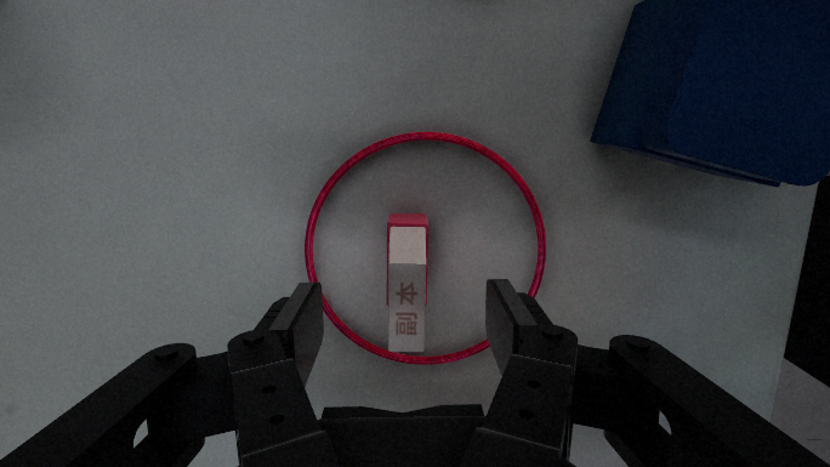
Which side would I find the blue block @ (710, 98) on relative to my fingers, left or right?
right
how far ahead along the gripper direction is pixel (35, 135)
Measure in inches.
2.5
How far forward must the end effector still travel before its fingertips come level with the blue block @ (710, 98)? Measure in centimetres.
0.6
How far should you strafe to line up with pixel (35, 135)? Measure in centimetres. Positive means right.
-17.1
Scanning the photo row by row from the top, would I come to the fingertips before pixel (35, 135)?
no
